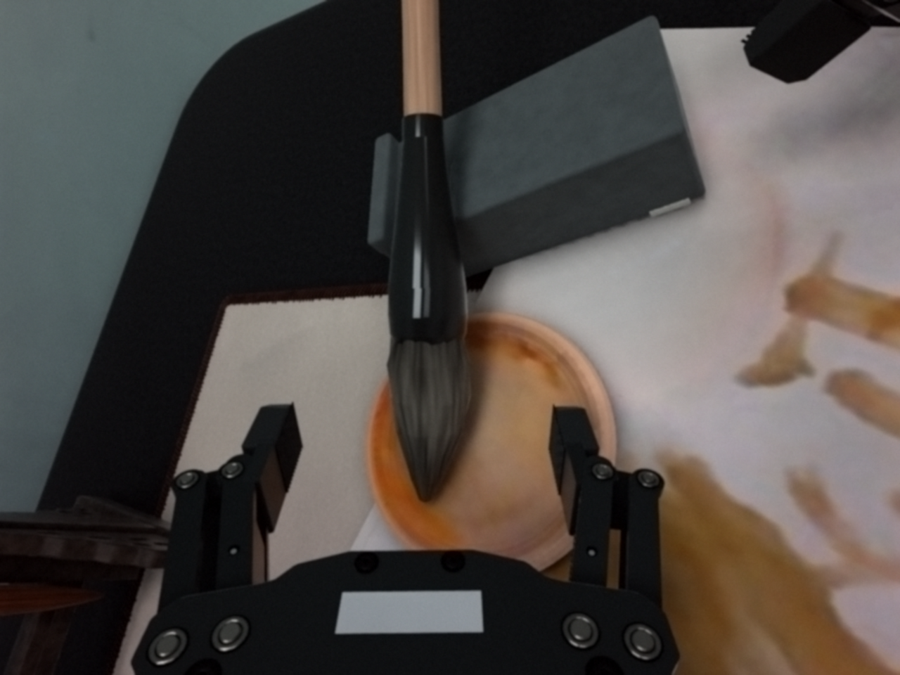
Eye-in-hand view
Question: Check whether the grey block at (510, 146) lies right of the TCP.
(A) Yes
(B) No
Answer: A

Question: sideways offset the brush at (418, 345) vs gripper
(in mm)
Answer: left: 4 mm

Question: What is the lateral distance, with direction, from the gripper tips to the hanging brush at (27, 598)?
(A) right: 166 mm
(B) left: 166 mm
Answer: B

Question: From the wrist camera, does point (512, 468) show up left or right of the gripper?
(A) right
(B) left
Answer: A

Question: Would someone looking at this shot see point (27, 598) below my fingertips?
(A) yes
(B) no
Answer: A

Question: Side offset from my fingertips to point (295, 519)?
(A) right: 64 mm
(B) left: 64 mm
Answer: B

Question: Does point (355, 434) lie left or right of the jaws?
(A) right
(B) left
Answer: B

